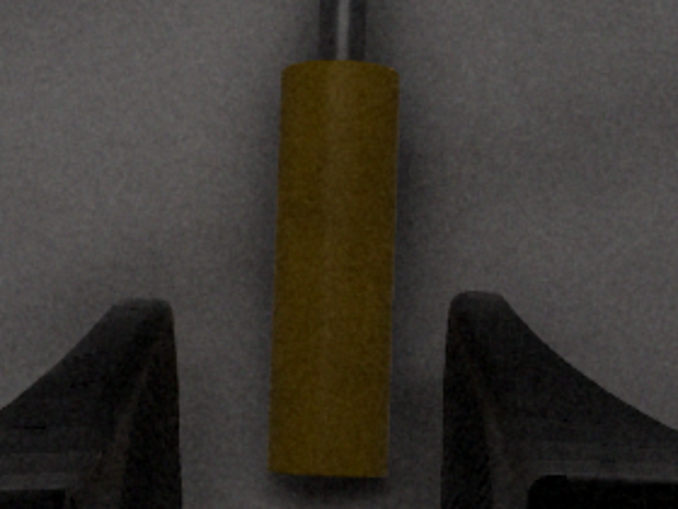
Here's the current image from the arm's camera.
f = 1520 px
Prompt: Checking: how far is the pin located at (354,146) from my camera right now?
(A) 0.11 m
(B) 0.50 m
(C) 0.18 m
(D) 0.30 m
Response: C

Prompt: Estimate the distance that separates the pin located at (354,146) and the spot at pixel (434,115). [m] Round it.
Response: 0.02 m

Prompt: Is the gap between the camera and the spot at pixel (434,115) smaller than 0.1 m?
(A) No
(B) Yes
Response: A

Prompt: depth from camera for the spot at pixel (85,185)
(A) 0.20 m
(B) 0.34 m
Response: A

